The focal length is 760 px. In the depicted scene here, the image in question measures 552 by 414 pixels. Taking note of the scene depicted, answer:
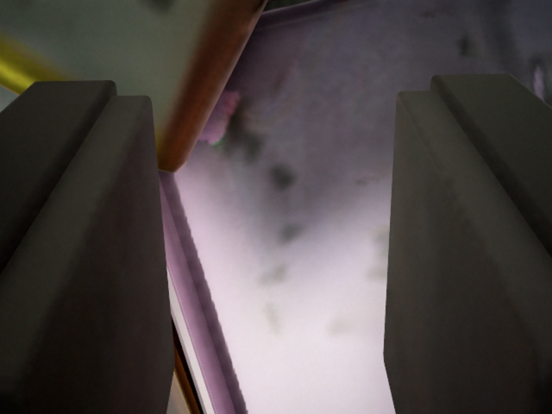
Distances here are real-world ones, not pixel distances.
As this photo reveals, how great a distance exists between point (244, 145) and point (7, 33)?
4.1 cm

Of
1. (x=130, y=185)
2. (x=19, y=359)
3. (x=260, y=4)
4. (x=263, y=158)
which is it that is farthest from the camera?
(x=263, y=158)

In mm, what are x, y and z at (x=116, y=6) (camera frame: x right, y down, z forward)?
(-23, -29, 112)

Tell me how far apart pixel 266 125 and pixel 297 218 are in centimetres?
1.7

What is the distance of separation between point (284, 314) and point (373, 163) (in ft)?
0.102

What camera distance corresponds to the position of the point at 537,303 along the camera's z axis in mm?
32

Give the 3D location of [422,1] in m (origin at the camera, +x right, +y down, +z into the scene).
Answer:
(0.024, -0.033, 0.123)

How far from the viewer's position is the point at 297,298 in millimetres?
134

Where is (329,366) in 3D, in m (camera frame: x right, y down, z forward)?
(0.009, 0.028, 0.135)

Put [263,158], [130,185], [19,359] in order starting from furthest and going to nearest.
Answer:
[263,158], [130,185], [19,359]

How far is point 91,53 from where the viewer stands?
113mm

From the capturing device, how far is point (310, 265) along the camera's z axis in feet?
0.435

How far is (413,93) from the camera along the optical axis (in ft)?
0.197

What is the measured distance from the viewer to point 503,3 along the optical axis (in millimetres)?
122

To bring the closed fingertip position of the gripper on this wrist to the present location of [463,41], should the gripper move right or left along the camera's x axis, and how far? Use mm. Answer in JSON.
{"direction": "right", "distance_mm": 30}

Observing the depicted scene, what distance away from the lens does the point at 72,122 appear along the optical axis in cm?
5.2

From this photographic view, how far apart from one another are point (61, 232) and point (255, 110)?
9.2cm

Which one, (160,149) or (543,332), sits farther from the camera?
(160,149)

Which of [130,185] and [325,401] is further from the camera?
[325,401]

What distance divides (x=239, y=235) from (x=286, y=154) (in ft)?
0.054

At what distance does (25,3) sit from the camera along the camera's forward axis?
11.4 cm

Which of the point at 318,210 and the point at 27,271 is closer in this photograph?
the point at 27,271

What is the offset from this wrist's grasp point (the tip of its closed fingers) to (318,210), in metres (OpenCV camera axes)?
(0.007, -0.002, 0.064)

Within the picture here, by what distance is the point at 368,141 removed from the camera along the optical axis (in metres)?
0.128

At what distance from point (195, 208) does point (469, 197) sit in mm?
94

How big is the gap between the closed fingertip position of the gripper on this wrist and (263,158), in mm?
64

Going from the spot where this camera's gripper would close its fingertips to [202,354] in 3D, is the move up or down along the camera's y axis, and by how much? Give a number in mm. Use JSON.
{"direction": "down", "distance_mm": 23}
